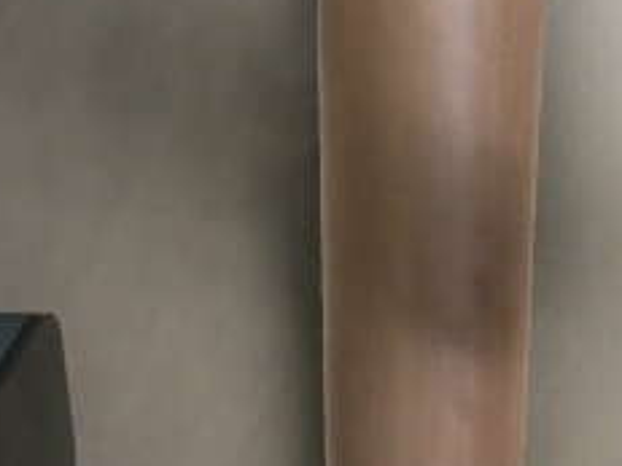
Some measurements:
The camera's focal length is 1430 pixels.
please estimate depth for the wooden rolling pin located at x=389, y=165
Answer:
It's about 153 mm away.
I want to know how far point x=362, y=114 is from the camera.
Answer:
Roughly 153 mm from the viewpoint.
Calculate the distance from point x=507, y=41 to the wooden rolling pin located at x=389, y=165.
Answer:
Approximately 18 mm.
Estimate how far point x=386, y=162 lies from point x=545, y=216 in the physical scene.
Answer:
About 34 mm apart.
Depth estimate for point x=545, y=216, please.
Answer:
About 179 mm from the camera.
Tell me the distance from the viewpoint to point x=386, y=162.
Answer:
It's 153 mm away.
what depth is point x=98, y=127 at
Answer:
That's 180 mm.
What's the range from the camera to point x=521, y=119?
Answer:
Somewhere near 155 mm.
